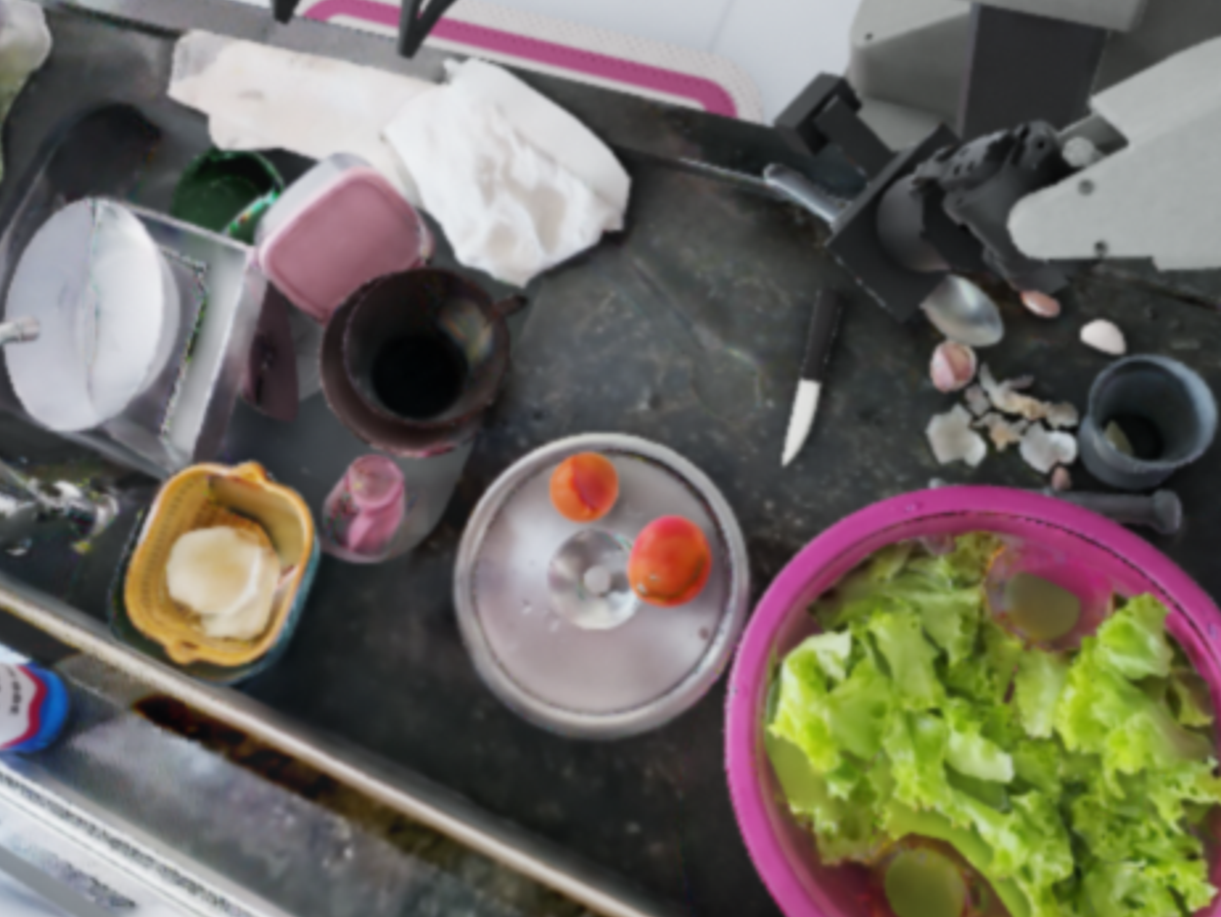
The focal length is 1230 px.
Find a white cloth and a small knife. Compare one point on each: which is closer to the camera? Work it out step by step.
White cloth: at (461, 149), depth: about 103.7 cm
Small knife: at (823, 342), depth: about 93.0 cm
Compare the depths: 93.0 < 103.7
Answer: small knife
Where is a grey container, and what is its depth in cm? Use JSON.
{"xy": [1158, 416], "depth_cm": 84.2}
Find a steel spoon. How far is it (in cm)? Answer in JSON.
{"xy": [973, 310], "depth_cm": 78.7}
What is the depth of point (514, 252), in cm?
101.9
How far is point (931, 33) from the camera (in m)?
1.516
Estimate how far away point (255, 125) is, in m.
1.149
